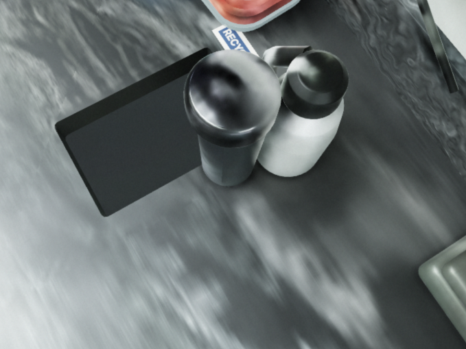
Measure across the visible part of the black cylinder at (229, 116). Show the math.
Physical size ≈ 7.8 cm
Endpoints: (183, 95), (266, 133)
Size in the image = √((266 − 183)² + (133 − 95)²) = 91 px
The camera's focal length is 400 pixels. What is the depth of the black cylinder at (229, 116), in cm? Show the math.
Distance from the camera = focal length × physical size ÷ size in the image = 400 × 7.8 ÷ 91 = 34.3 cm
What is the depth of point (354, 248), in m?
0.490
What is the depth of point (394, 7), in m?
0.471
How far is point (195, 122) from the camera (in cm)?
33.7
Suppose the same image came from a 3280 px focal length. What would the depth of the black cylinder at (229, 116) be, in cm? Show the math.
Distance from the camera = focal length × physical size ÷ size in the image = 3280 × 7.8 ÷ 91 = 281.1 cm
